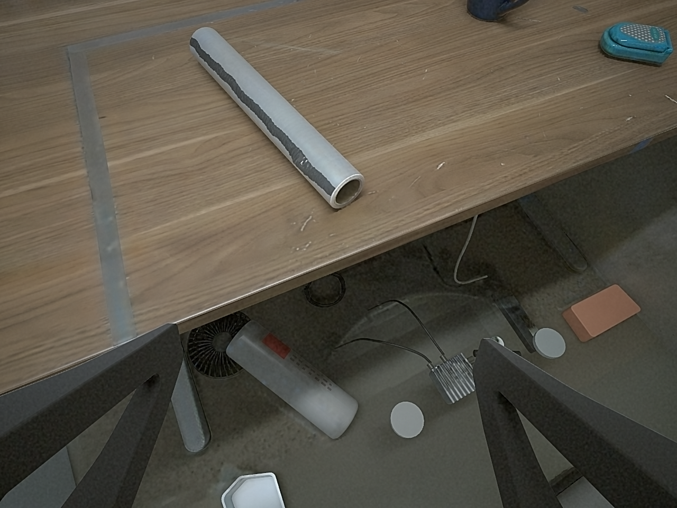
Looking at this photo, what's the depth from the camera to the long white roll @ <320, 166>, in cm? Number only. 38.9
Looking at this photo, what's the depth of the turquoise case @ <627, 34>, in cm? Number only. 54.3
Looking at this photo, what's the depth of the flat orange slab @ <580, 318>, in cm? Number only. 122.6
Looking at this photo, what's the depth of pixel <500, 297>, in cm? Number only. 128.7
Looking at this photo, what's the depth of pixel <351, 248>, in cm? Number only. 39.0
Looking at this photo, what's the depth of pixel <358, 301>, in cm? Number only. 129.7
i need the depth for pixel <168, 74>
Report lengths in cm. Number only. 51.9
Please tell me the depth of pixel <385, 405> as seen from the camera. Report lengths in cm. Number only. 113.5
